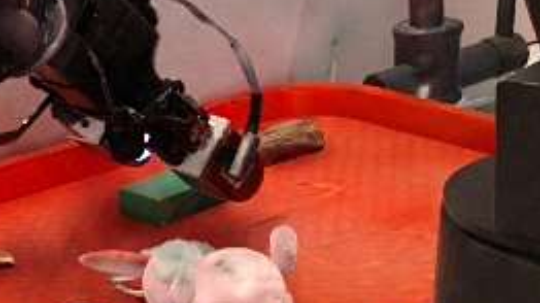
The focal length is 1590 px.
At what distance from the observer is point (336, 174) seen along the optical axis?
0.81 m

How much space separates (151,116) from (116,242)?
7.4cm

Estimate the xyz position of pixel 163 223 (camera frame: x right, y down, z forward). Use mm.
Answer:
(-50, 34, 742)

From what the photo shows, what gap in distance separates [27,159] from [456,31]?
26.6 centimetres

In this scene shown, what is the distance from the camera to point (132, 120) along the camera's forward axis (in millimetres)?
684

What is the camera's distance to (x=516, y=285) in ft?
1.51

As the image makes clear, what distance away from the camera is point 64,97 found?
0.72m

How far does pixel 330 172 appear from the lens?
0.81m

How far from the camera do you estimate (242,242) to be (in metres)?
0.72

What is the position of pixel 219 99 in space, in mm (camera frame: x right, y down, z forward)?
(-28, -29, 892)

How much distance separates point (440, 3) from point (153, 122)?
286 mm

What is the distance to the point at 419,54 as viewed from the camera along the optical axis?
3.015ft

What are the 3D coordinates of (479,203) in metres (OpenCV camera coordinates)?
(0.064, 0.016, 0.491)

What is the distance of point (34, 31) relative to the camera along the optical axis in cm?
67.1

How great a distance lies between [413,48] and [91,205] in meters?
0.24

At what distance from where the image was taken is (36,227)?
750 millimetres
